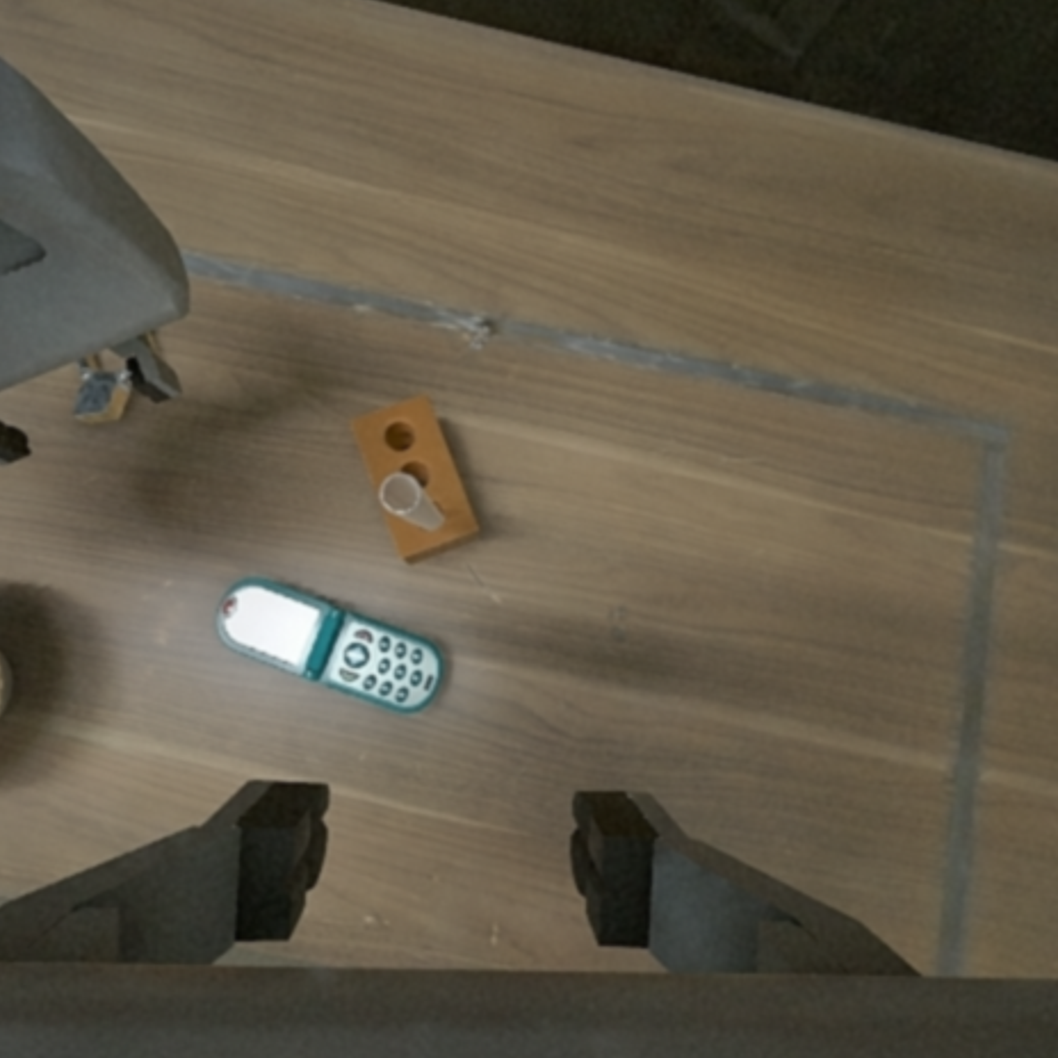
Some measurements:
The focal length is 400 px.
Query: So how long's the teal flip phone seen at (x=388, y=655)?
Result: Approximately 159 mm.
Query: How wide is the teal flip phone seen at (x=388, y=655) where the fingers would close on it?
Result: I'd estimate 52 mm.
Query: Report the depth value at the teal flip phone seen at (x=388, y=655).
Result: Its depth is about 273 mm.
Query: What distance separates the clear test tube seen at (x=420, y=498) from the teal flip phone seen at (x=388, y=655)?
Result: About 154 mm, straight-line.
